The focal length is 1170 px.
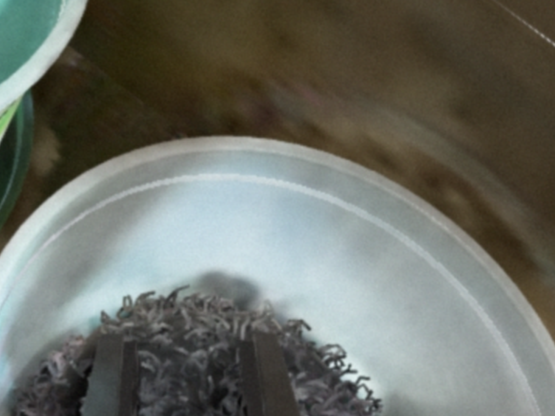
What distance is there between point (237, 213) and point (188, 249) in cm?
1.4

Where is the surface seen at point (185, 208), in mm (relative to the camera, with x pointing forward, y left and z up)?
(229, 18, 0)

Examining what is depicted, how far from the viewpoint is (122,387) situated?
0.596 feet

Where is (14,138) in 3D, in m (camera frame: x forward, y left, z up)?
(0.262, 0.059, 0.016)

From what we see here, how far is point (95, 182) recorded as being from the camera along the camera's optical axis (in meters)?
0.202

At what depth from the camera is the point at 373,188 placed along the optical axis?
225 millimetres

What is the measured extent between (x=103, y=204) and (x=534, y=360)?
0.279 ft

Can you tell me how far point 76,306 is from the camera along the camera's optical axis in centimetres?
23.8

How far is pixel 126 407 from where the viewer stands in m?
0.176

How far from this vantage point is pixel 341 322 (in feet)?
0.835

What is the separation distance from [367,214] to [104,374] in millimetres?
70

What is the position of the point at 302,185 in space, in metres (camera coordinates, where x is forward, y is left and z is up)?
(0.228, -0.005, 0.004)

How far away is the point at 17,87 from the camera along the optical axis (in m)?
0.190

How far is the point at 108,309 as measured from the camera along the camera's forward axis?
24.9cm

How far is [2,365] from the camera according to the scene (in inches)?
8.43
